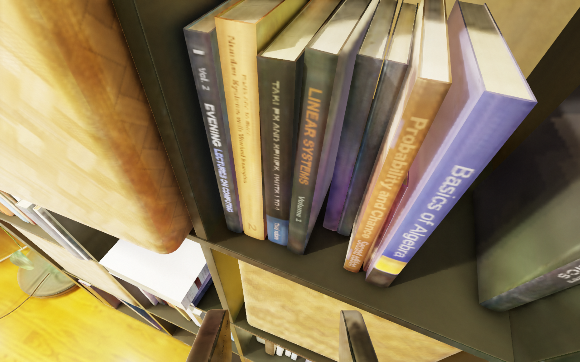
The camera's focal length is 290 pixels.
Pixel (182,296) lies at a distance from the black book at (393,66) of about 21.5 inches.
The camera is separated from the black book at (393,66) by 7.6 inches.
For pixel (528,144) versus pixel (23,358), closer to the camera is pixel (528,144).
The scene depth at pixel (182,296) is 21.9 inches.
Pixel (391,235) is at a depth of 10.0 inches.
